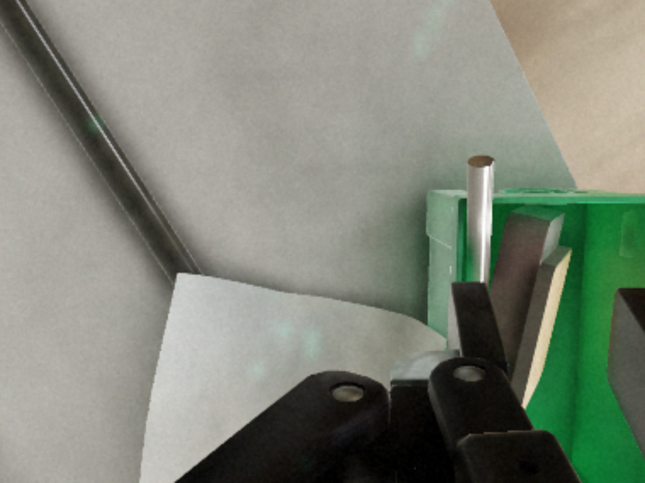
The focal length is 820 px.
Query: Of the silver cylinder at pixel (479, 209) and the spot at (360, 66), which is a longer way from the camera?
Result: the spot at (360, 66)
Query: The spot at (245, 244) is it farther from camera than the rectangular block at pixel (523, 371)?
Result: yes
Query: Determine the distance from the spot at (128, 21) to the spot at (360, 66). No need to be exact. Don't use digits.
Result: nine centimetres
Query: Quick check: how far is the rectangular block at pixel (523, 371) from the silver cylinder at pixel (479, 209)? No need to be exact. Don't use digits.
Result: six centimetres
